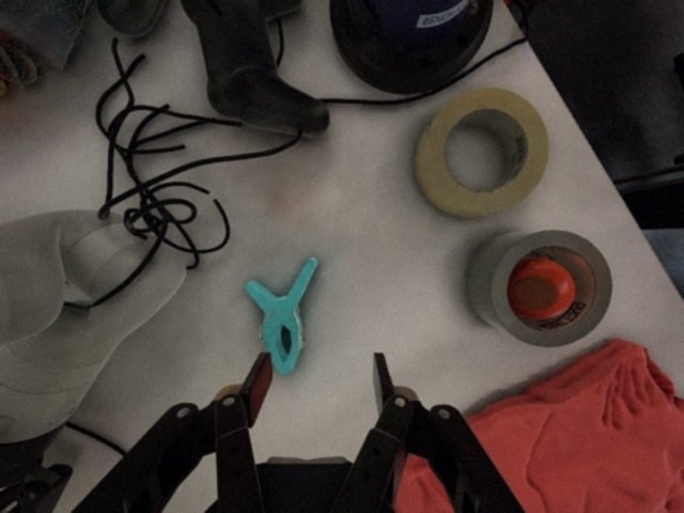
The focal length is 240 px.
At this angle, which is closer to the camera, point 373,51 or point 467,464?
point 467,464

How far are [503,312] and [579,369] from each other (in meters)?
0.128

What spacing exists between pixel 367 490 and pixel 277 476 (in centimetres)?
3.3

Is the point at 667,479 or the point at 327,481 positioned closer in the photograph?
the point at 327,481

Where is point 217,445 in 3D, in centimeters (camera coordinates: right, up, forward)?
(-4.6, -7.0, 8.9)

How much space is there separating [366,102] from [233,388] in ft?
0.865

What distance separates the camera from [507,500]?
0.249 feet

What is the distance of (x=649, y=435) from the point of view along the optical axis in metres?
0.227

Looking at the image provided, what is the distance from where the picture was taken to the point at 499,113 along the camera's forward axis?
22.2cm

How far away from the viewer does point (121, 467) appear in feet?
0.279

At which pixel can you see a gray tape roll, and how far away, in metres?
[497,261], 0.209 metres

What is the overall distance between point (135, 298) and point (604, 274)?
0.397m

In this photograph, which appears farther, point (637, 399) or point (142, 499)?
point (637, 399)

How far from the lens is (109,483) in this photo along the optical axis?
80 millimetres

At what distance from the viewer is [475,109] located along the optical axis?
0.719 ft

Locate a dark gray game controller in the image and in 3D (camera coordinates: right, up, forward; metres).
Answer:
(237, 86), at (-0.084, 0.138, 0.194)

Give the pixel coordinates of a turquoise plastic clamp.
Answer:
[275,310]

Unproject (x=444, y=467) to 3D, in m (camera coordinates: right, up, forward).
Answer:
(0.045, -0.094, 0.107)

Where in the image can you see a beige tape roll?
(473, 109)

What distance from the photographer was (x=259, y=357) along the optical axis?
0.150m

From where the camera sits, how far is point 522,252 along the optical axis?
0.677 feet
